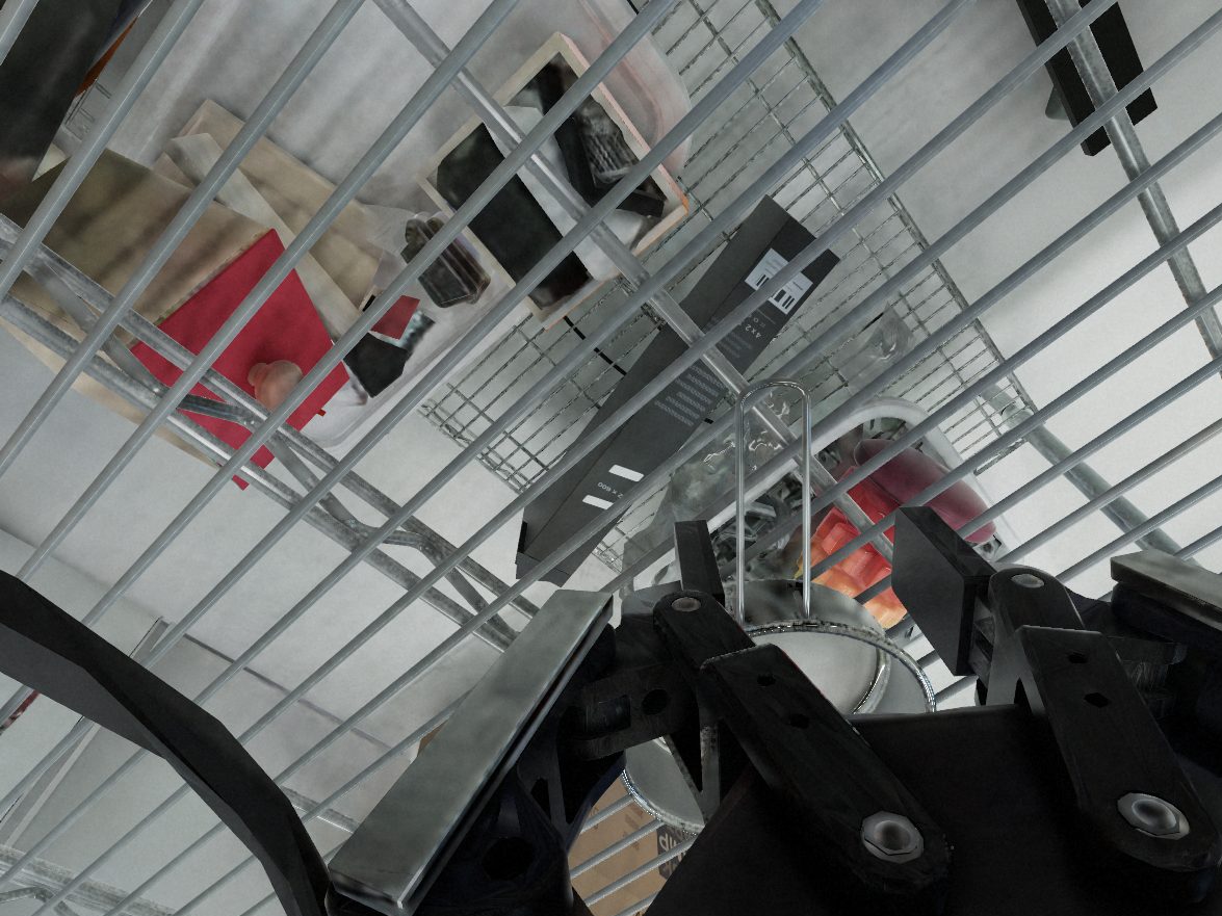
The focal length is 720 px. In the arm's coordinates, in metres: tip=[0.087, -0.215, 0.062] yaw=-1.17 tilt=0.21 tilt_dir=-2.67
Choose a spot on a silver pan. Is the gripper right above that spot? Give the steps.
Silver pan: pixel (813, 618)
Going straight down, the gripper lands at: (769, 472)
Gap right in the picture ≈ 0.009 m
Gap up in the picture ≈ -0.034 m
Picture right, in the arm's axes = (cos(yaw), sin(yaw)) = (cos(-1.17), sin(-1.17)) = (0.390, -0.921)
Picture up, in the arm's axes = (-sin(yaw), cos(yaw)) = (0.921, 0.390)
Move = gap right × picture right + gap up × picture up = 0.009 × (0.390, -0.921) + (-0.034) × (0.921, 0.390) = (-0.028, -0.022) m
Goal = tip + move = (0.087, -0.215) + (-0.028, -0.022) = (0.059, -0.237) m
Length of the move = √((-0.028)² + (-0.022)²) = 0.036 m
Lined up (within 0.02 m)? 0.036 ≥ 0.02, so no
